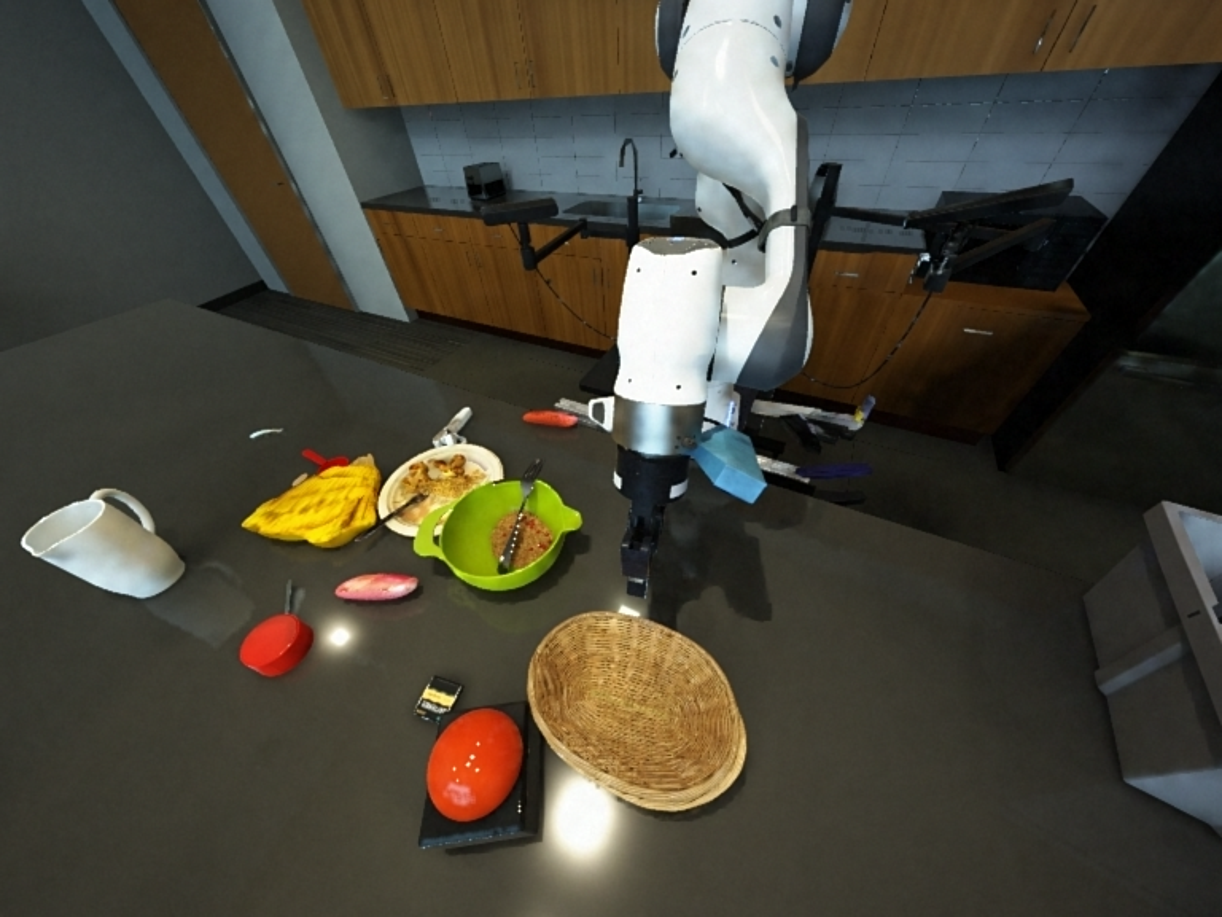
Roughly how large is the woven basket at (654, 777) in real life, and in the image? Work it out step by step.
Physical size ≈ 22.8 cm
Edge pixels: (534, 654), (736, 755)
Size in pixels = √((736 − 534)² + (755 − 654)²) = 226 px
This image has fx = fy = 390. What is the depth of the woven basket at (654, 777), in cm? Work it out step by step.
Depth = focal length × physical size / size in pixels = 390 × 22.8 / 226 = 39.3 cm
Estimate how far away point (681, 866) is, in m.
0.379
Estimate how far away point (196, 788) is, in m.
0.442
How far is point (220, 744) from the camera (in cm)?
47.2
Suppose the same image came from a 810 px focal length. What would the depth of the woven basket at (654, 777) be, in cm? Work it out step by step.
Depth = focal length × physical size / size in pixels = 810 × 22.8 / 226 = 81.7 cm
